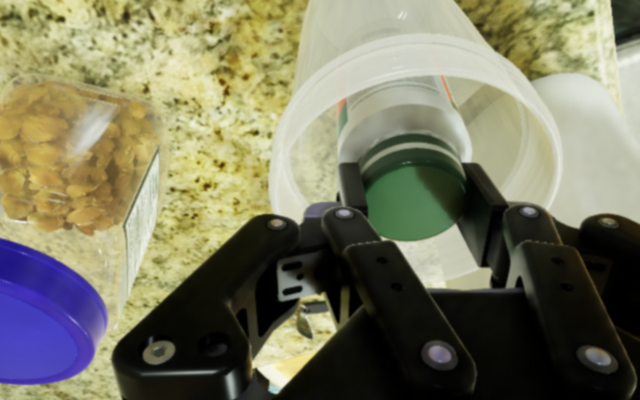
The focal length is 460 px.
(1) Depth to the spot at pixel (145, 294), please. (Unit: millimetres) Number only.
Solution: 511
(2) I need the actual distance from the spot at pixel (456, 128) to the spot at pixel (327, 213), not the on-screen one. (Unit: millimetres) Number only.
Solution: 66
(3) Depth order question: does the spot at pixel (225, 37) come after the spot at pixel (182, 369) going away from the camera?
Solution: yep
(4) Please report the distance between the lens and the spot at pixel (327, 213). (Unit: millimetres) Number only.
Solution: 127
(5) What distance is there between the spot at pixel (145, 294) and the spot at pixel (182, 369) in millimetres? Number only.
Solution: 471
(6) If I'm looking through this camera, how far away is the spot at pixel (456, 128) in millimetres? Number only.
Solution: 164
(7) From the camera, how far is the spot at pixel (184, 207) in millimetres? Number only.
Solution: 422
